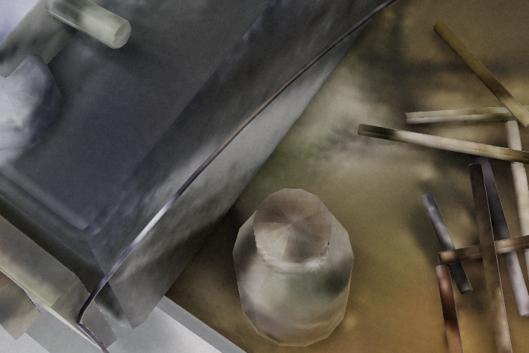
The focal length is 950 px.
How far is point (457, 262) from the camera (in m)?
0.246
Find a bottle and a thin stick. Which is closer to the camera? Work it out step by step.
Bottle: at (305, 258), depth: about 20.6 cm
Thin stick: at (428, 118), depth: about 26.5 cm
Depths: 20.6 < 26.5
Closer to the camera: bottle
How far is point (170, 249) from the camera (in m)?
0.237
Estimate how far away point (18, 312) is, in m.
0.225
